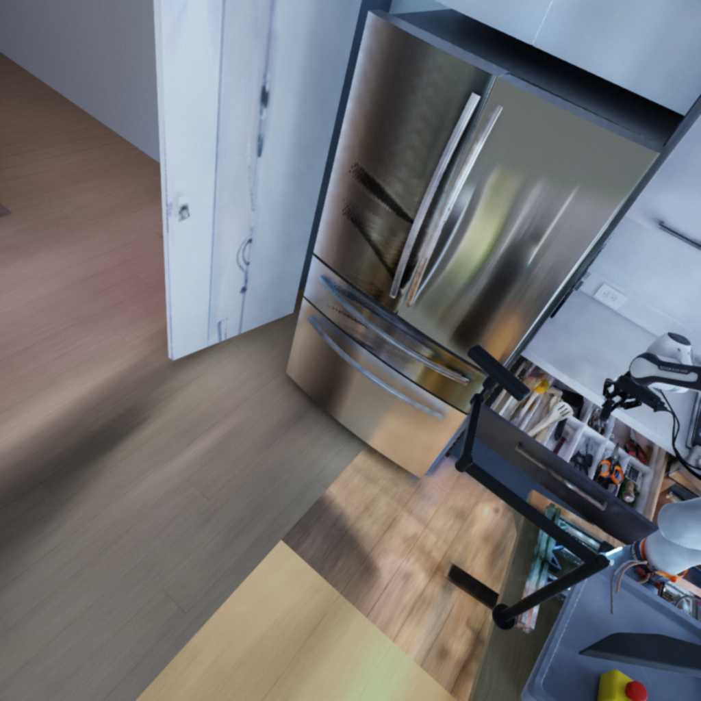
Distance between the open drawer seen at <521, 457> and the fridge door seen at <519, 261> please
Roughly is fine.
About 2 feet.
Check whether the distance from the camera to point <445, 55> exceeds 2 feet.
Yep.
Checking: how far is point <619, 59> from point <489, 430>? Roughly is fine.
About 4 feet.
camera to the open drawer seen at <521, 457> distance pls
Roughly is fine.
About 6 feet.
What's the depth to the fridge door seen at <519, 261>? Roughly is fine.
About 5 feet.
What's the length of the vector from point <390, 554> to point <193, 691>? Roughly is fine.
About 3 feet.
